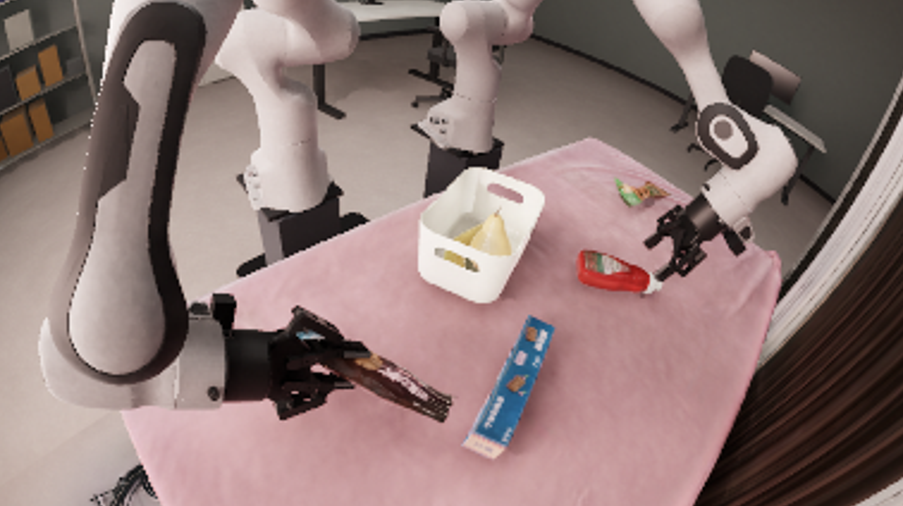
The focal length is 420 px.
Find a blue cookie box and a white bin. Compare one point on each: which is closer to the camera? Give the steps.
Blue cookie box: at (483, 430), depth ≈ 47.0 cm
White bin: at (462, 196), depth ≈ 78.5 cm
Compare the depths: 47.0 < 78.5
Closer to the camera: blue cookie box
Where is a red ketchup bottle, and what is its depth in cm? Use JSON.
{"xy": [612, 268], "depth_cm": 72.6}
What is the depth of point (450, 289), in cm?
68.0
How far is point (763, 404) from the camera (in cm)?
62.1
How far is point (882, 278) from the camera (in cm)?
37.6
